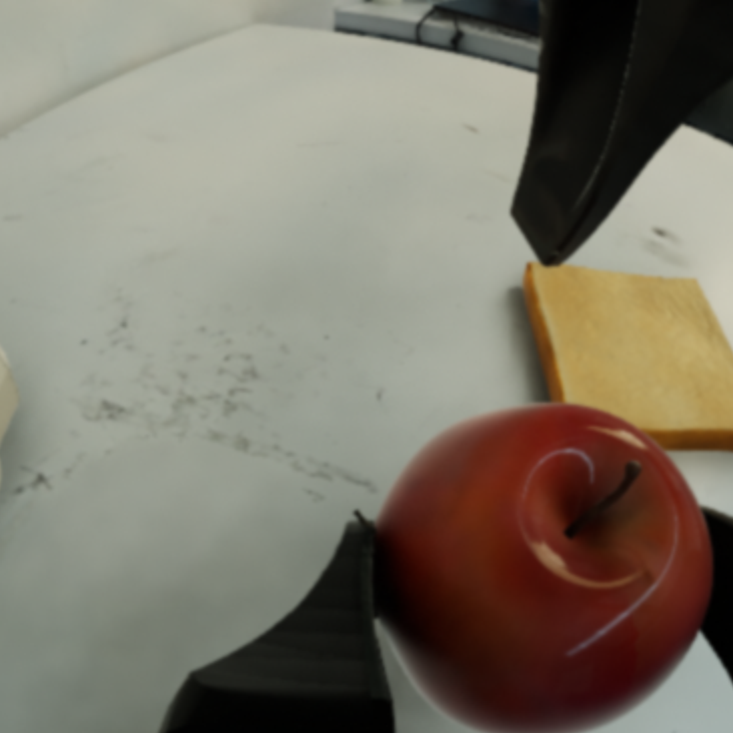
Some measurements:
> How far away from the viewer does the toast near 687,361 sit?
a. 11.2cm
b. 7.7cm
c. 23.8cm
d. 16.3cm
c
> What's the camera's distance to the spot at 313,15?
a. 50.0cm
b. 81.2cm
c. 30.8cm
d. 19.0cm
b
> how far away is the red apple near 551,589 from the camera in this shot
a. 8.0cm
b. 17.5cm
a
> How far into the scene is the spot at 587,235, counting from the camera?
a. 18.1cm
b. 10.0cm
b
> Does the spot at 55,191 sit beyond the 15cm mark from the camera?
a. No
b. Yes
b
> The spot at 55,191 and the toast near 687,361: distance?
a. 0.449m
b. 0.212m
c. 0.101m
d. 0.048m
a
